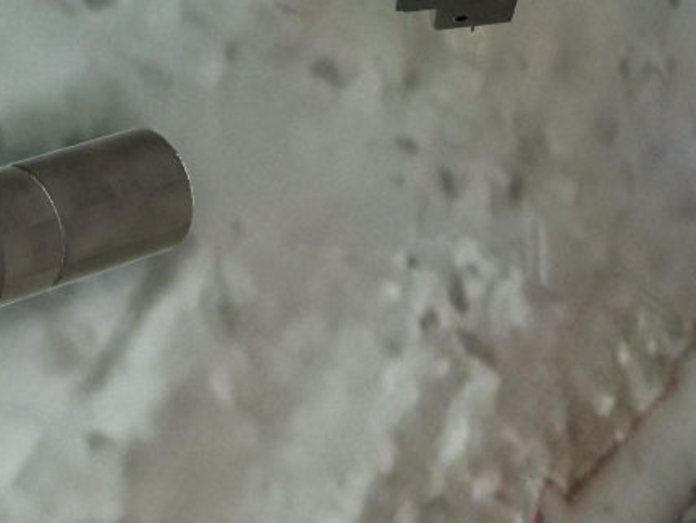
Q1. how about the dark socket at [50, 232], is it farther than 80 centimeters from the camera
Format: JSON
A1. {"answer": false}

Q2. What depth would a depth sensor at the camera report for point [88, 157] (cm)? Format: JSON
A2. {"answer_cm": 38.7}

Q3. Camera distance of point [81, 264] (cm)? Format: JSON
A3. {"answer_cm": 38.3}

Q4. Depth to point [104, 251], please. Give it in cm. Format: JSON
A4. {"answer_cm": 38.5}

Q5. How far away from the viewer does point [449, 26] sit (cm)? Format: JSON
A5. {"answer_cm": 38.7}

